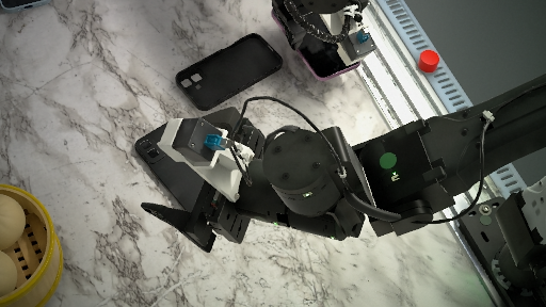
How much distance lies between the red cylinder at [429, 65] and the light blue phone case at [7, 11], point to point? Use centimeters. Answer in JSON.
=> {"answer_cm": 62}
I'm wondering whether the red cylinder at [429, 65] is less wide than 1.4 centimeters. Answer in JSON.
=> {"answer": false}
